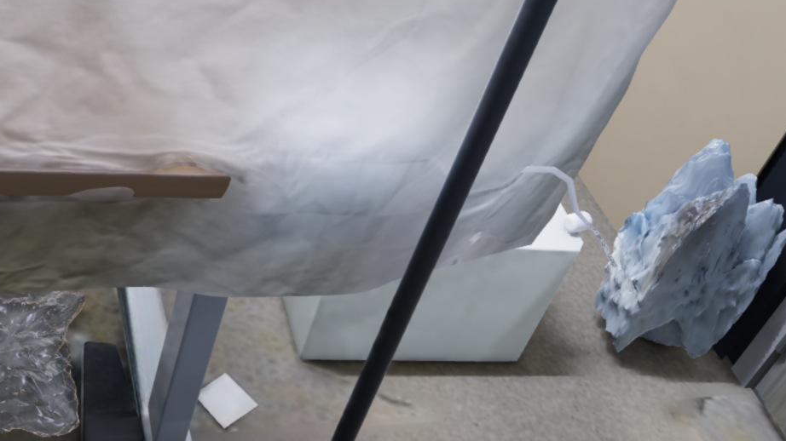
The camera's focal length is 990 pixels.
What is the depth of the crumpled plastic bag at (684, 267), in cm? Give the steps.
Real size ≈ 38.2 cm
Edge pixels: (613, 337), (755, 200)
Size in the image = sqrt((755 - 613)^2 + (337 - 200)^2) = 197 px
Depth = focal length * real size / size in the image = 990 * 38.2 / 197 = 192.0 cm
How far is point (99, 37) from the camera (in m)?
0.689
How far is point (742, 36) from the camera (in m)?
2.029
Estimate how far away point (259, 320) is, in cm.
184.2
